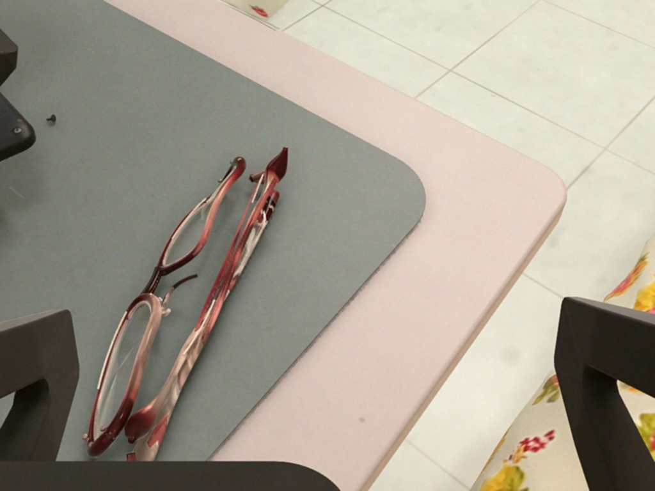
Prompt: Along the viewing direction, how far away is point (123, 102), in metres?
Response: 0.364 metres

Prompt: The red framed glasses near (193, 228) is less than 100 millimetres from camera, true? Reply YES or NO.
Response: NO

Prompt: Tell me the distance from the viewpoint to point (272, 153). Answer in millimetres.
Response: 342 millimetres

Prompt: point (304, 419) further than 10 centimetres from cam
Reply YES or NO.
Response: YES

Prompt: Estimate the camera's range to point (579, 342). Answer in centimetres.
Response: 12.5 centimetres

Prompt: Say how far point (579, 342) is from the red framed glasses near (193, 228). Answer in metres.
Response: 0.192 metres

